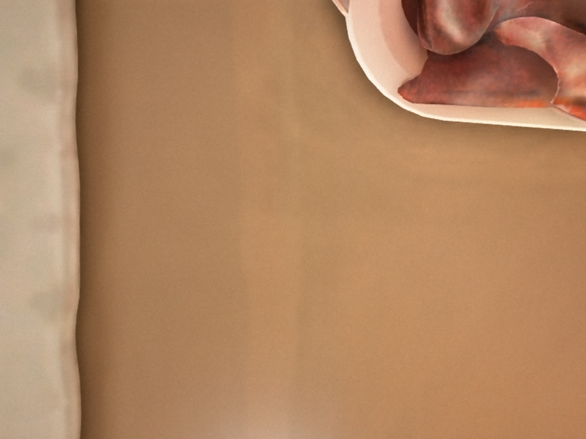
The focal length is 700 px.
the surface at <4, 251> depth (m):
0.177
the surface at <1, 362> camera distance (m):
0.186
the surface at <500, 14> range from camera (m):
0.168
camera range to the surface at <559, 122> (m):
0.178
